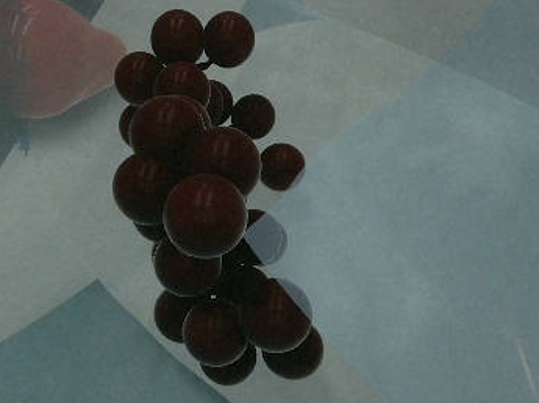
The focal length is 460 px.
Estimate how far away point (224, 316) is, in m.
0.132
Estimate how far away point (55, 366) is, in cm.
14.9
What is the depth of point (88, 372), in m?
0.153
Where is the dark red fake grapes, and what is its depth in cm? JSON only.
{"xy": [155, 189], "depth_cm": 11.8}
